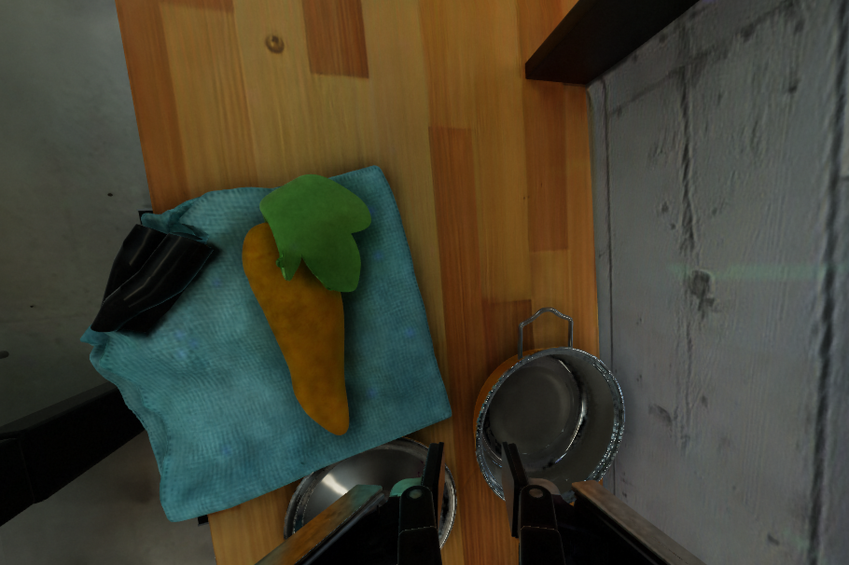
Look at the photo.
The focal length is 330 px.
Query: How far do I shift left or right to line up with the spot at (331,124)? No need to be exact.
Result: Close to 3 in to the left.
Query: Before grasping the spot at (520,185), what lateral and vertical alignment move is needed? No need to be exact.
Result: 1 in to the right and 6 in up.
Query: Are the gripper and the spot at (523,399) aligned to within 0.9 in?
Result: no
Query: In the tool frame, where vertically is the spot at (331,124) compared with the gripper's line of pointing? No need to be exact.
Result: Estimate: 7 in up.
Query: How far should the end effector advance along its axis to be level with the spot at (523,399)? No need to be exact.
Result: The spot at (523,399): 2 in.
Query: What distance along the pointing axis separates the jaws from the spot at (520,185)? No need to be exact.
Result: Still 2 in.
